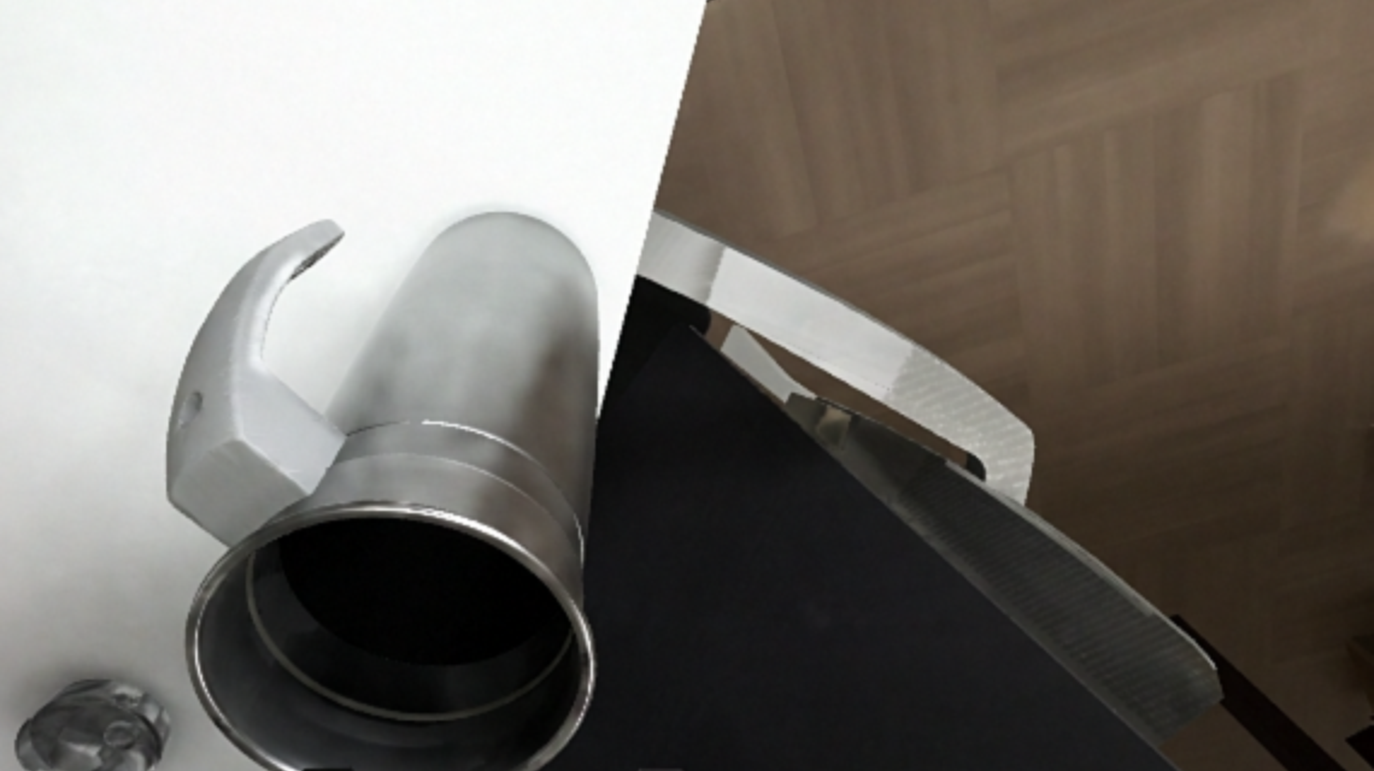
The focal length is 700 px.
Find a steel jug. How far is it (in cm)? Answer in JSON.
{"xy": [423, 661], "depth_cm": 19.3}
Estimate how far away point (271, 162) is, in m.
0.327
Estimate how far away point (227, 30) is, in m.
0.305
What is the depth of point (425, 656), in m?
0.195
